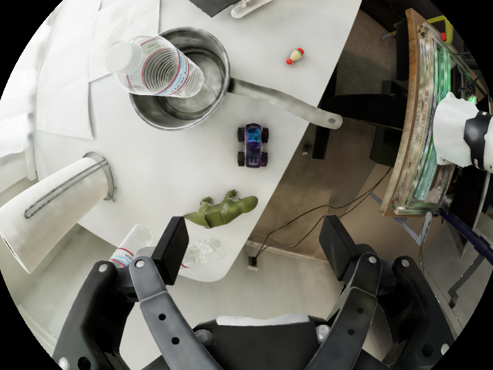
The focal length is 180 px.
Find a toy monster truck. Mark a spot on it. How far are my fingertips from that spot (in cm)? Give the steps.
Where the fingertips would meet: at (254, 215), depth ≈ 11.8 cm
Toy monster truck: at (253, 145), depth ≈ 27.0 cm
Ahead = object depth - fingertip depth = 27.0 - 11.8 = 15.2 cm
Right of the fingertips ≈ 0.5 cm
Down from the fingertips ≈ -8.1 cm
Total distance = √(ahead² + right² + down²) = √(15.2² + 0.5² + (-8.1)²) = 17.2 cm
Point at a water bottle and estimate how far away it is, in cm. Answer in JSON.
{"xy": [167, 62], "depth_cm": 11.9}
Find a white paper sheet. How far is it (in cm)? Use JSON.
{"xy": [71, 110], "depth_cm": 25.9}
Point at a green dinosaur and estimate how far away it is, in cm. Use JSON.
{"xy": [217, 218], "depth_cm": 32.2}
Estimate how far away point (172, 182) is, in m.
0.351
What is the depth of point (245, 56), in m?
0.250
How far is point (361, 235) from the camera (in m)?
1.391
